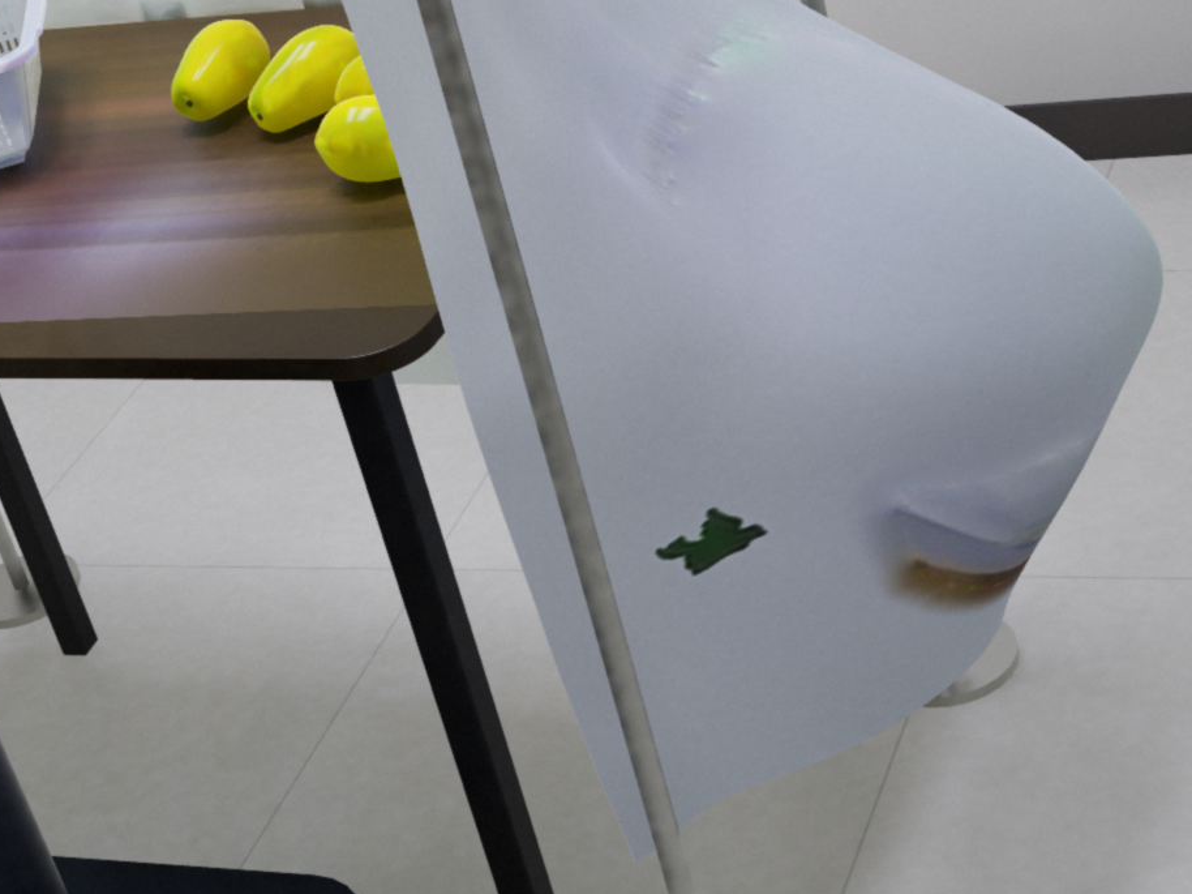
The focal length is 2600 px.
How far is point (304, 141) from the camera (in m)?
2.097
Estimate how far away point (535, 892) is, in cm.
201.9
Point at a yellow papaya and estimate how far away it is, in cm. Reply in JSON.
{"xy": [204, 68], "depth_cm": 215.1}
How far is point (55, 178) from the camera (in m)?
2.178
